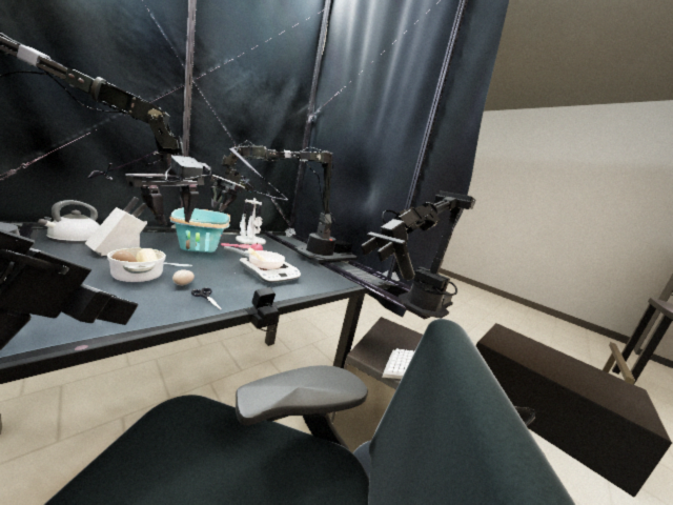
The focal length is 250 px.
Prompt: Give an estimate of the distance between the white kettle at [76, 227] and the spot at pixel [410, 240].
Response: 1.132 m.

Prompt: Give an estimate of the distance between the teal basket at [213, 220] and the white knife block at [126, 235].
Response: 0.356 m.

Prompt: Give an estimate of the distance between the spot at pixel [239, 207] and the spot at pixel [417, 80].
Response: 0.985 m.

